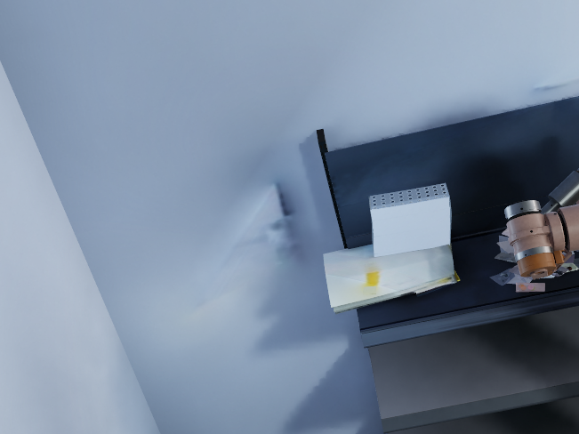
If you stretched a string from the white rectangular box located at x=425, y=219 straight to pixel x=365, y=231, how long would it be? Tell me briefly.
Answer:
0.20 meters or so.
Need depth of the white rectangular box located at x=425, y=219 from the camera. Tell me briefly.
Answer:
The depth is 2.73 meters.
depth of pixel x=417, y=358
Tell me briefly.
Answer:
I'd say 2.99 meters.
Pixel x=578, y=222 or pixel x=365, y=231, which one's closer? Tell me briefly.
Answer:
Pixel x=578, y=222 is nearer.
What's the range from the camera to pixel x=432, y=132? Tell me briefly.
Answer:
About 2.67 meters.
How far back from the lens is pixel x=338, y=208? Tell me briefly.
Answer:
Its depth is about 2.79 meters.
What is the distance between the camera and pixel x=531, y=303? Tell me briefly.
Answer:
Close to 2.60 meters.
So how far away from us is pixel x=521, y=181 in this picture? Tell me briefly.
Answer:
Maybe 2.78 meters.
